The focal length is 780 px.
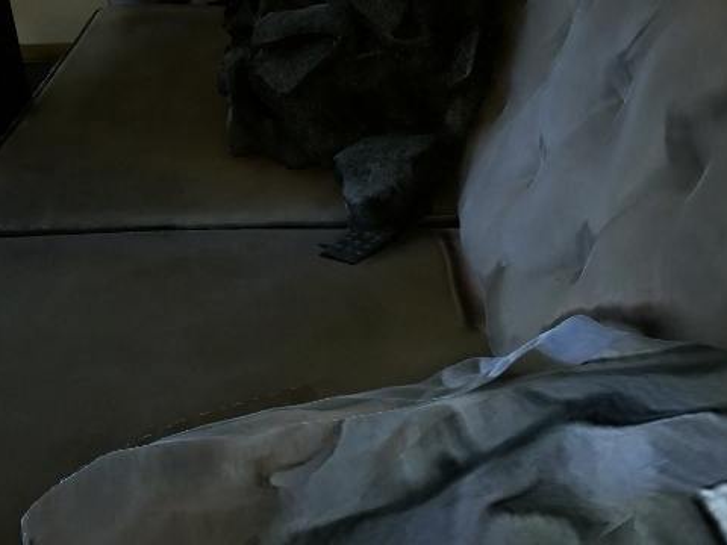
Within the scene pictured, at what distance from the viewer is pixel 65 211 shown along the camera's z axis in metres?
0.876

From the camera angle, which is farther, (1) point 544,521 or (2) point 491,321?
(2) point 491,321

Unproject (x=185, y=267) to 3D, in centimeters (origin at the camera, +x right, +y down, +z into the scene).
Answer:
(-17.3, -0.5, 76.9)

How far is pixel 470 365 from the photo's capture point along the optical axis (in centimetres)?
63.6

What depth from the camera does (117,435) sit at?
573 millimetres

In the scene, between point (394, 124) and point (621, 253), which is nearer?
point (621, 253)

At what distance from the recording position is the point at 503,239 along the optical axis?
710mm

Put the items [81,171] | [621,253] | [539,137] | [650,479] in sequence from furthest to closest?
[81,171]
[539,137]
[621,253]
[650,479]

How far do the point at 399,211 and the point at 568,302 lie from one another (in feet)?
1.017

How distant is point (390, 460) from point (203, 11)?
1199mm

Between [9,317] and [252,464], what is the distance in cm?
34.2

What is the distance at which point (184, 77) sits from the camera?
45.97 inches

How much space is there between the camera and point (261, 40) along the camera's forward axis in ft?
2.920

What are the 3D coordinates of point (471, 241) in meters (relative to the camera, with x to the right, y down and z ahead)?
(0.108, -0.031, 0.768)

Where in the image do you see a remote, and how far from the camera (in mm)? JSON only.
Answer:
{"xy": [347, 249], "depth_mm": 803}

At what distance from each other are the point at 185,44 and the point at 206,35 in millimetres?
54

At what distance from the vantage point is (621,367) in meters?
0.430

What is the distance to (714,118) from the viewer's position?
44.0cm
